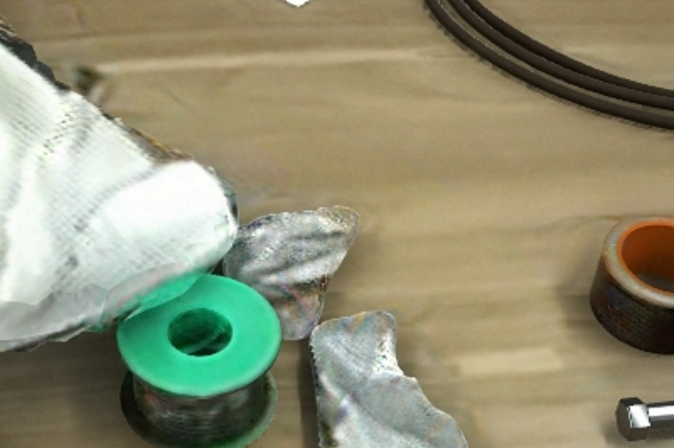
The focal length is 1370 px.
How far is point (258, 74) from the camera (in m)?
0.56
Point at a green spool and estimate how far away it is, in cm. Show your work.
Pixel: (196, 361)
Edges: (126, 366), (270, 366)
Size in pixels = 270 − 126 = 144 px
True size ≈ 4.2 cm
Distance = focal length × true size / size in pixels = 1370 × 4.2 / 144 = 40.0 cm
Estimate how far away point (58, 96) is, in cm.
45.9
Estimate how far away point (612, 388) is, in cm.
44.8
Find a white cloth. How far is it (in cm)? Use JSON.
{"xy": [61, 231], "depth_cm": 40.1}
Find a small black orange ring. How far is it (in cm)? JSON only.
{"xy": [668, 317], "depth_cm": 44.8}
